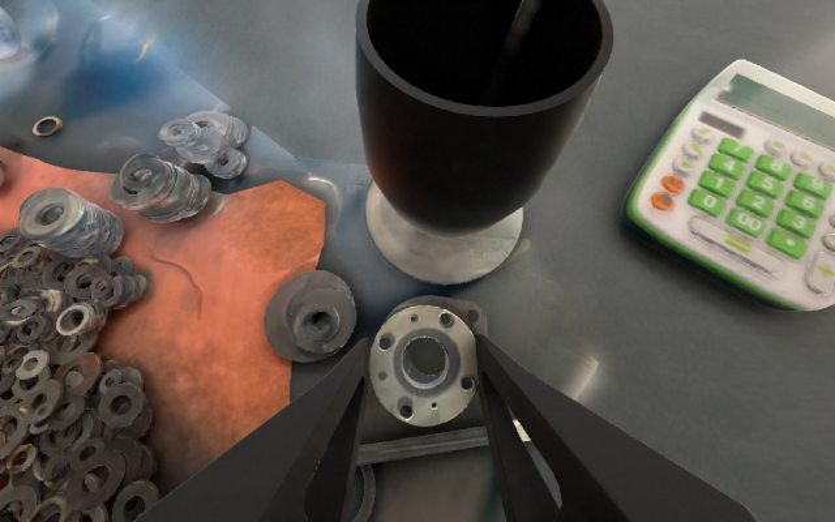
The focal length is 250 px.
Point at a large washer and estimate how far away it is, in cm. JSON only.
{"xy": [338, 299], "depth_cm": 14.7}
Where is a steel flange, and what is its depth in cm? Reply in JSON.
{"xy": [412, 324], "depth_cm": 10.8}
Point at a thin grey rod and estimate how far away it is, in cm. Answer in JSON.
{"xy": [471, 440], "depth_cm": 12.5}
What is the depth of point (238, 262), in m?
0.162
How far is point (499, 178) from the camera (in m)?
0.077
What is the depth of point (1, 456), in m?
0.121
